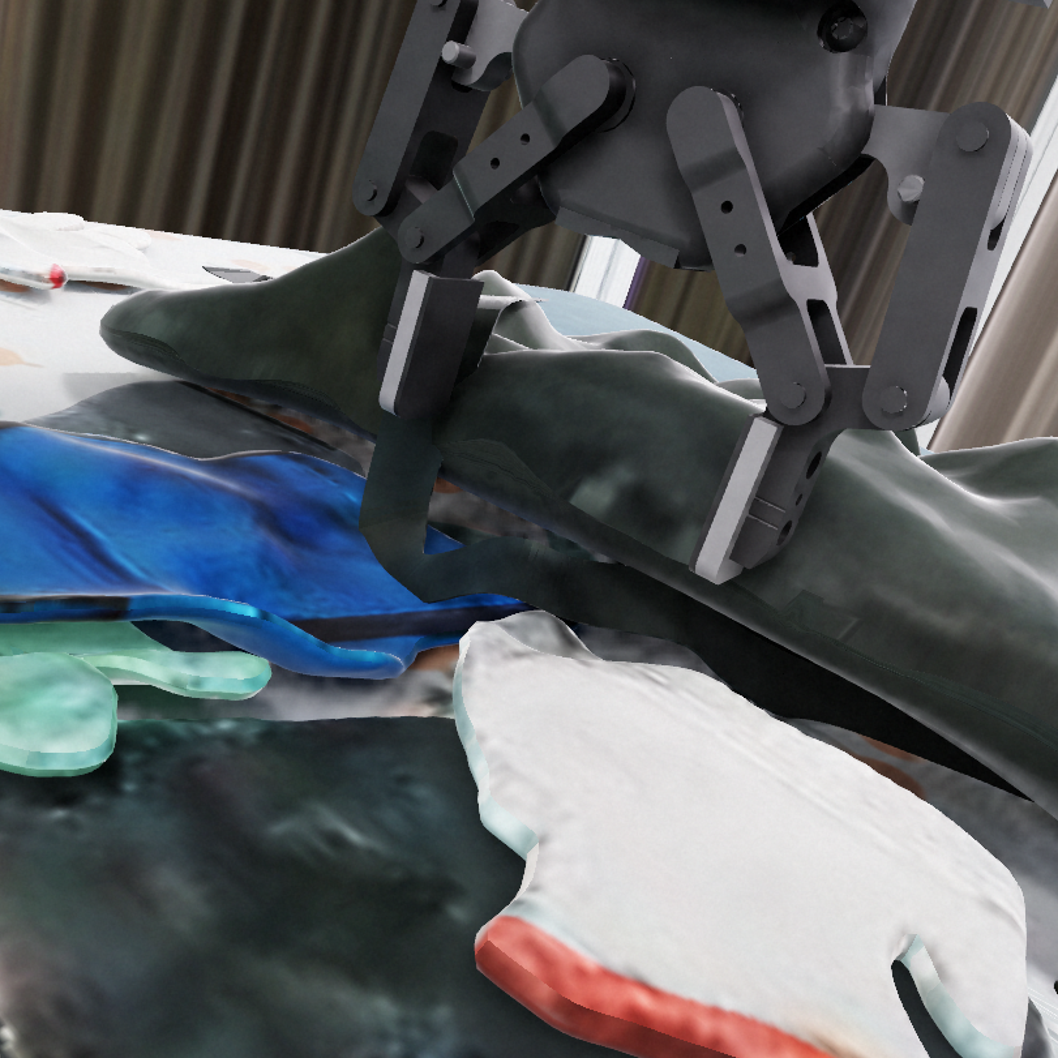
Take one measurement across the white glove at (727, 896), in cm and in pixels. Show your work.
True size ≈ 9.2 cm
Edges: (474, 779), (1024, 1035)
Size in the image = √((1024 − 474)² + (1035 − 779)²) = 607 px
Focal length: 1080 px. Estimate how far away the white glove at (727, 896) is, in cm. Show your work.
Depth = focal length × true size / size in the image = 1080 × 9.2 / 607 = 16.4 cm
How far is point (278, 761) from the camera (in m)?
0.189
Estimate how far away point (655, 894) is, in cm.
16.7
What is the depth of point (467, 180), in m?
0.247
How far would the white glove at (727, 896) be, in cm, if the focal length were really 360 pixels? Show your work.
Depth = focal length × true size / size in the image = 360 × 9.2 / 607 = 5.5 cm
